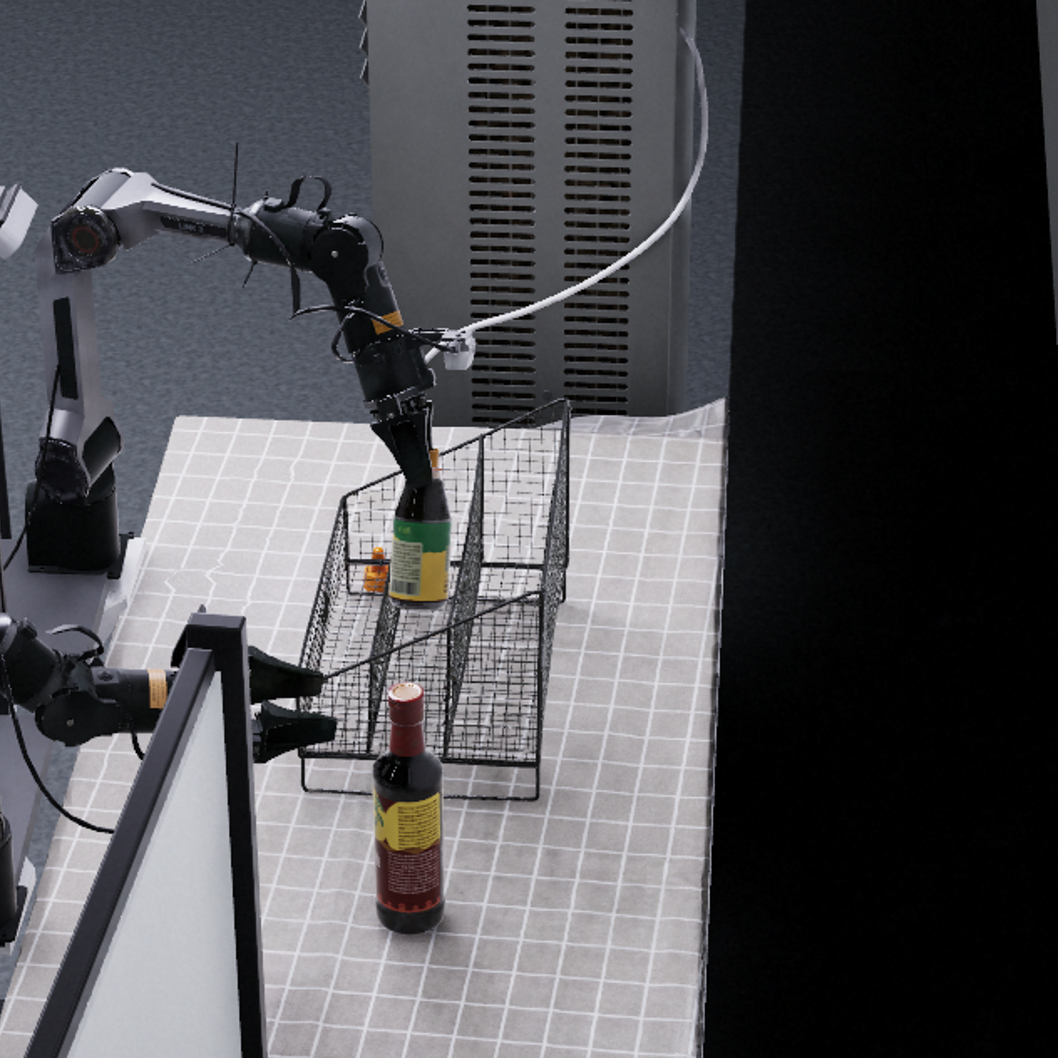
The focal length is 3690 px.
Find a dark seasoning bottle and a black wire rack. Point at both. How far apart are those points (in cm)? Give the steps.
Dark seasoning bottle: at (407, 889), depth ≈ 327.7 cm
Black wire rack: at (466, 596), depth ≈ 356.8 cm
Offset across the image ≈ 27.0 cm
Depth offset = 356.8 − 327.7 = 29.1 cm
Total distance = √(offset across the image² + depth offset²) = √(27.0² + 29.1²) = 39.7 cm
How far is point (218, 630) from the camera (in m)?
2.638
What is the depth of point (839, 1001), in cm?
440.7
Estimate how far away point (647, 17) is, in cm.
391.8
